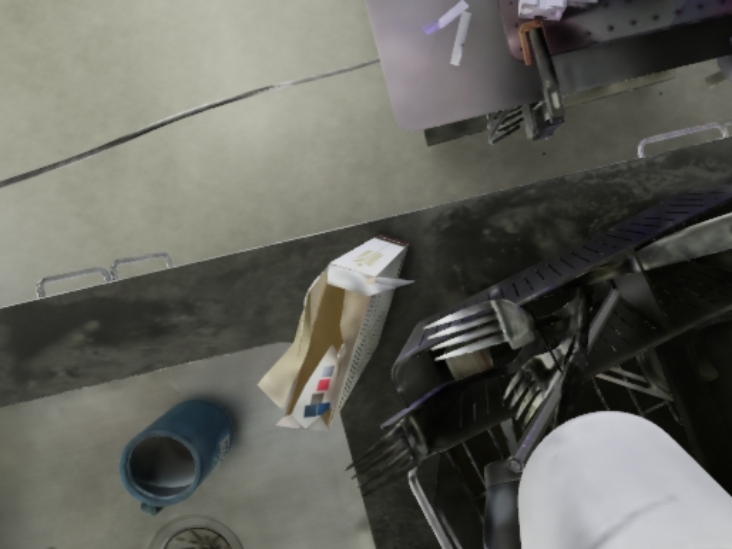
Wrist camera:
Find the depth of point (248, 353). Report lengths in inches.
26.8
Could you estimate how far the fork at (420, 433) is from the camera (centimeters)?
32.7
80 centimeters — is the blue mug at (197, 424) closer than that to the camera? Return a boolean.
true
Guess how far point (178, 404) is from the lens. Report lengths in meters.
0.685
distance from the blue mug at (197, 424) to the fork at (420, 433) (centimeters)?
38.0
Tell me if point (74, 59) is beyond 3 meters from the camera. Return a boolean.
false
